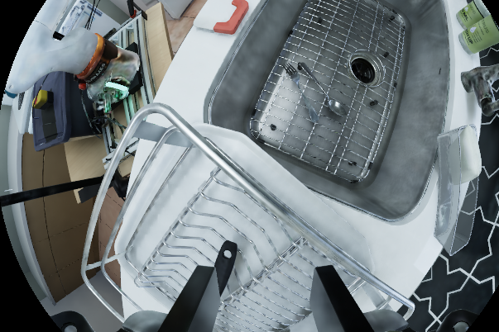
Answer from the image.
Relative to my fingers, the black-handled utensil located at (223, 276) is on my left.
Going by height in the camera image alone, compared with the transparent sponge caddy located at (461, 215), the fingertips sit lower.
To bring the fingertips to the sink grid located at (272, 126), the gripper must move 0.021 meters to the right, 0.118 meters up and 0.397 meters forward.
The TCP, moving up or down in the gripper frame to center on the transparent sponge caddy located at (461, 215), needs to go 0.066 meters down.
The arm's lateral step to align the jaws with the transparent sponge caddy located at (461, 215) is 0.380 meters to the right.
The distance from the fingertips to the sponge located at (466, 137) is 0.309 meters.
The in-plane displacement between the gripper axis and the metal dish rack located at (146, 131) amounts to 0.106 meters to the left and 0.072 meters up.
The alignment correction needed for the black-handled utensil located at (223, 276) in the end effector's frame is 0.052 meters to the left and 0.104 meters down.
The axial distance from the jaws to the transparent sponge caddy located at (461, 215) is 0.132 meters.
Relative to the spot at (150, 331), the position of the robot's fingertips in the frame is higher.
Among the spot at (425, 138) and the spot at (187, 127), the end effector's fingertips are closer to the spot at (187, 127).
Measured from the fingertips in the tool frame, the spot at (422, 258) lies 0.325 meters to the right, 0.163 meters down and 0.173 meters forward.
